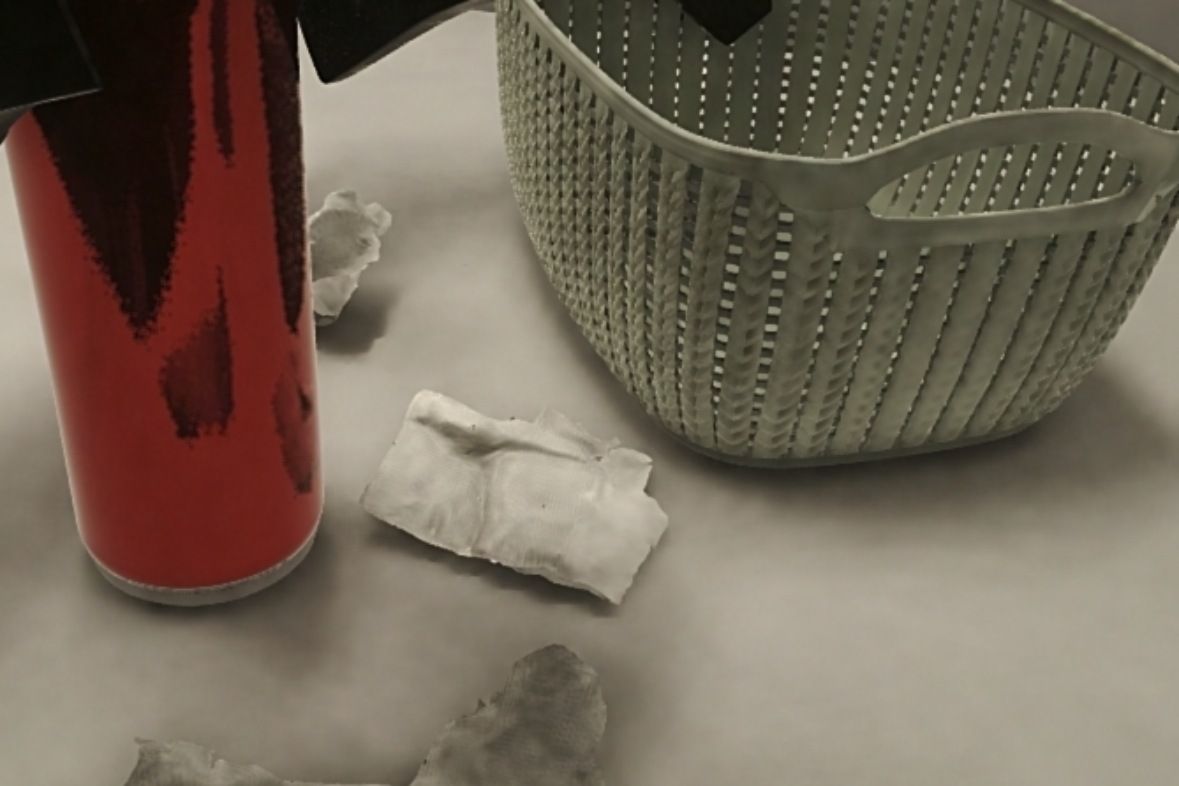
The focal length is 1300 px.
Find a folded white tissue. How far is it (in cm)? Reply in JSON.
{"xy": [430, 487], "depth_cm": 31.5}
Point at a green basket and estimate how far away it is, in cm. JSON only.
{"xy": [820, 265], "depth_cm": 29.0}
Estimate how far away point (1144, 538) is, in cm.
32.2
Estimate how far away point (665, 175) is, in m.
0.294
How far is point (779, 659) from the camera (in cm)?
28.3
